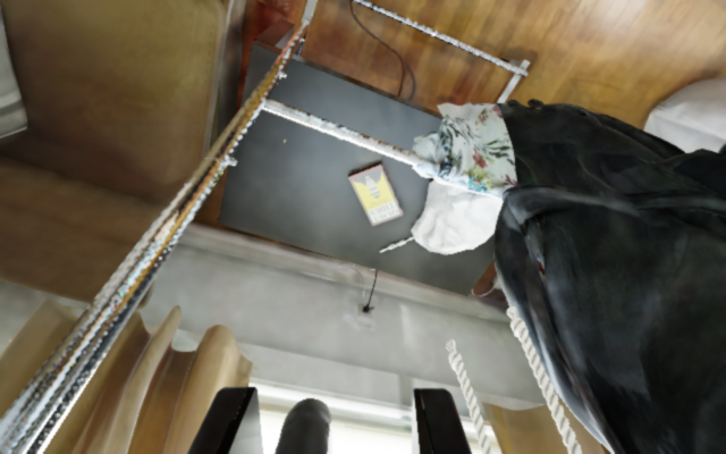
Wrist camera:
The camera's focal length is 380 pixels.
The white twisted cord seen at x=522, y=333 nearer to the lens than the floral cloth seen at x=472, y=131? Yes
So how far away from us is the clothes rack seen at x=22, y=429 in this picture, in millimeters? It's roughly 173 mm from the lens.
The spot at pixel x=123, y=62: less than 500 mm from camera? No
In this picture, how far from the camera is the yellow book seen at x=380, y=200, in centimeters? 114.9 cm from the camera.
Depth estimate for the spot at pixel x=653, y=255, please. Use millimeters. I'd say 512 mm.
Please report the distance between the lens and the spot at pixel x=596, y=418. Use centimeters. Roughly 43.8 cm.
